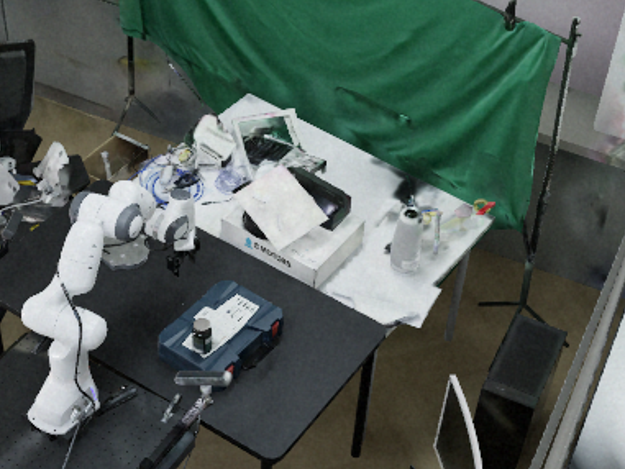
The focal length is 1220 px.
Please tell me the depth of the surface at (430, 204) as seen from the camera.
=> 4.71 metres
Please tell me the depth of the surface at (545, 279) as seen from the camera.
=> 5.45 metres
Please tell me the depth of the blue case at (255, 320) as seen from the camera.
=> 4.07 metres
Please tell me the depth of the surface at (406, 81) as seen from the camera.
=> 4.67 metres
